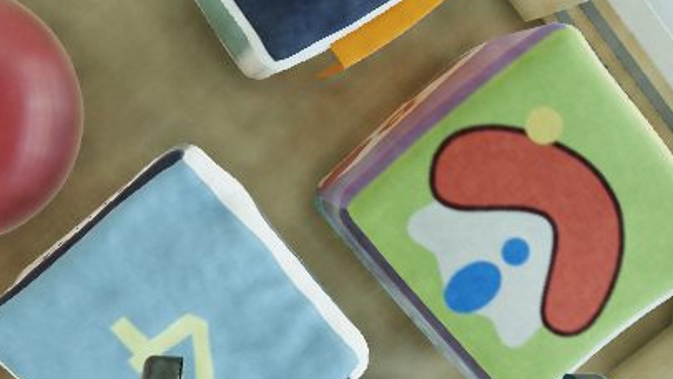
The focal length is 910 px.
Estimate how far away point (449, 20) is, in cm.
30.7
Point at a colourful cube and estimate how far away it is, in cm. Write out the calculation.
Location: (469, 196)
Opposite edges: (422, 86), (616, 335)
Span in the image = √((616 - 422)² + (335 - 86)²) = 316 px
Real span ≈ 9.0 cm
Distance from the camera = focal length × real span / span in the image = 910 × 9.0 / 316 = 25.9 cm
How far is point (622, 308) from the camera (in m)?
0.24
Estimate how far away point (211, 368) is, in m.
0.24
